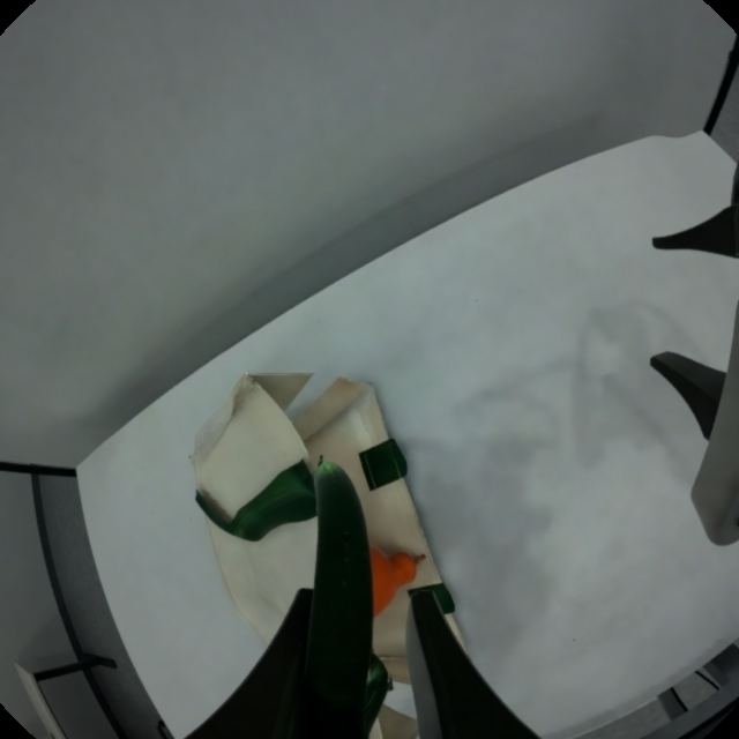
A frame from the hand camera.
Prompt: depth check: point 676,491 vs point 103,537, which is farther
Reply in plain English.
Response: Point 103,537 is further away.

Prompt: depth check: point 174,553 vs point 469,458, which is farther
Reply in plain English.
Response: Point 174,553 is further away.

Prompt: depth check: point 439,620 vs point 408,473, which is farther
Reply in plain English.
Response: Point 408,473 is further away.

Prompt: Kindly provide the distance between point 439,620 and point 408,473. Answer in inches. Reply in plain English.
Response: approx 10.4 inches

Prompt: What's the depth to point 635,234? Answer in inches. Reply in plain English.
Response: The depth is 11.5 inches.

